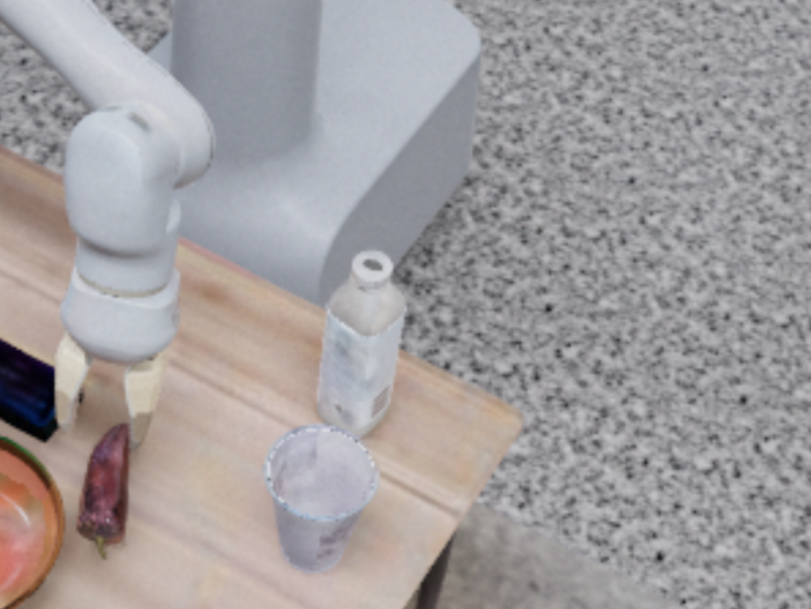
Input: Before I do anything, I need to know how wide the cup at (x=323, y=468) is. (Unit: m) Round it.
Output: The cup at (x=323, y=468): about 0.1 metres.
